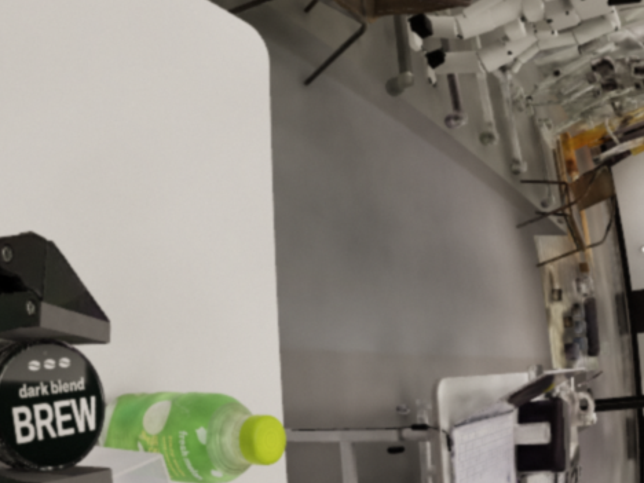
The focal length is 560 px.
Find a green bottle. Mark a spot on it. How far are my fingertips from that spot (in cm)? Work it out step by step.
Where the fingertips would meet: pixel (73, 405), depth ≈ 15.6 cm
Green bottle: pixel (172, 419), depth ≈ 34.0 cm
Ahead = object depth - fingertip depth = 34.0 - 15.6 = 18.4 cm
Right of the fingertips ≈ -2.1 cm
Down from the fingertips ≈ 3.8 cm
Distance = √(ahead² + right² + down²) = √(18.4² + (-2.1)² + 3.8²) = 18.9 cm
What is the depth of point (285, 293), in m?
1.793
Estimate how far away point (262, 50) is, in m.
0.614
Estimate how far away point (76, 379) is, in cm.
14.7
